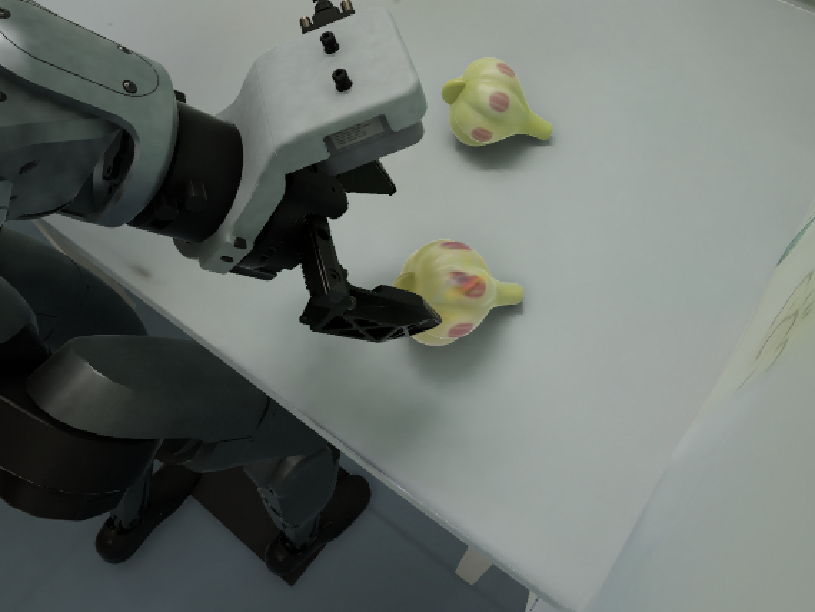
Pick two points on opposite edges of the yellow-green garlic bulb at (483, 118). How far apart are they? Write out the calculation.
Actual size ≈ 5.5 cm
Edge pixels: (457, 137), (523, 91)
Size in the image = √((523 - 457)² + (137 - 91)²) = 80 px
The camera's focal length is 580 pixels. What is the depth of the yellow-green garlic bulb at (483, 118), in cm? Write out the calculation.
Depth = focal length × actual size / size in the image = 580 × 5.5 / 80 = 39.9 cm
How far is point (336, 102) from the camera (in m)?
0.20
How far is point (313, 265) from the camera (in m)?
0.22
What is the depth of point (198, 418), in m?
0.43
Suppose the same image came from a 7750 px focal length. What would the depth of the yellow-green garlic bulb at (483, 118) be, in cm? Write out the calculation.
Depth = focal length × actual size / size in the image = 7750 × 5.5 / 80 = 532.8 cm
